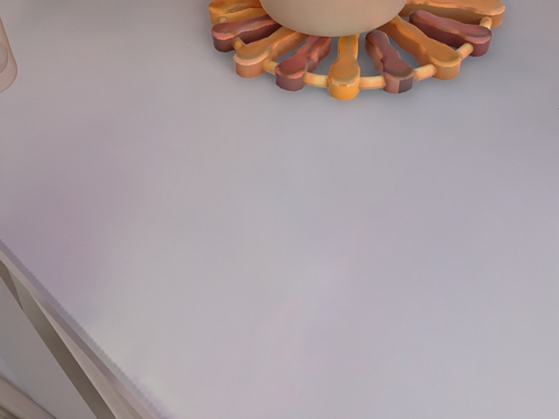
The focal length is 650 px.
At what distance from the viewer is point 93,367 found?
0.597 meters

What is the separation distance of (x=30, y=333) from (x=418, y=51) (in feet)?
1.031

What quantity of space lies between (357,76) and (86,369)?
415mm

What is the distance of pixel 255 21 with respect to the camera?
0.352 m

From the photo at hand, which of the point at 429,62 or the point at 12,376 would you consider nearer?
the point at 12,376

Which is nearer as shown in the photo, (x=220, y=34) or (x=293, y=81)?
(x=293, y=81)

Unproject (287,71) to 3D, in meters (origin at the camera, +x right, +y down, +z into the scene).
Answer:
(0.004, -0.068, 0.323)

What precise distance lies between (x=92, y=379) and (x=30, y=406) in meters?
0.379

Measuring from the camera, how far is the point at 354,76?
12.51 inches

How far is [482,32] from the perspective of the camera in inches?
13.19

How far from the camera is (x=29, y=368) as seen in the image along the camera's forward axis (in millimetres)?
340

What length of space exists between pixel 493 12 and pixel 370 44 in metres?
0.070

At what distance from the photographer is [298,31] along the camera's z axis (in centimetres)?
34.0

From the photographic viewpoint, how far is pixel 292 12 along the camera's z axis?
329 millimetres

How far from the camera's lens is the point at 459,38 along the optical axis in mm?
337

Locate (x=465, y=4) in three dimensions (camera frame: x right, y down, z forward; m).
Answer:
(0.100, -0.111, 0.352)
